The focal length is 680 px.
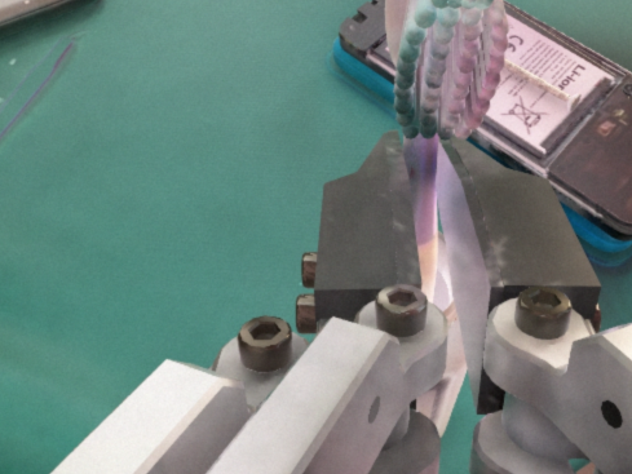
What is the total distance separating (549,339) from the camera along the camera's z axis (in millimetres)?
64

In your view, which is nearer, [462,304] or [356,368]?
[356,368]

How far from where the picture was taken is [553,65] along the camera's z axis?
0.306 metres

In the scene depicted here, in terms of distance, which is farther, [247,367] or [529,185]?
[529,185]

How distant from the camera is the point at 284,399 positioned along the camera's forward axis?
5.0 centimetres

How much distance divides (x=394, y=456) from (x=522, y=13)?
29.7 cm

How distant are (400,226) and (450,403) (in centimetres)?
12.8

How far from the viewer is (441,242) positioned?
16.6 centimetres

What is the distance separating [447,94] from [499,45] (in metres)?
0.012

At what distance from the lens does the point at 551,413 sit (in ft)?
0.206

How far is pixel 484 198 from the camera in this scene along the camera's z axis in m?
0.092

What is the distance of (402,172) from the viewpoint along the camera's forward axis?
10.0 cm

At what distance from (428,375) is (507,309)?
0.011 metres

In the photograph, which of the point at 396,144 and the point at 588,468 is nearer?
the point at 396,144

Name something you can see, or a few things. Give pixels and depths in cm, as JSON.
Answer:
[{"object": "blue phone cover", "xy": [361, 75], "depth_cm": 32.8}]

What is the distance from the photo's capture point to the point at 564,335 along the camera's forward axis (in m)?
0.065

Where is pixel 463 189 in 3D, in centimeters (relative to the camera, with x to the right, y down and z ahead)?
(2.1, -0.7, 9.5)

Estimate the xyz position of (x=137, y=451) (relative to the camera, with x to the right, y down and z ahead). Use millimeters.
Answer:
(-12, 15, 47)
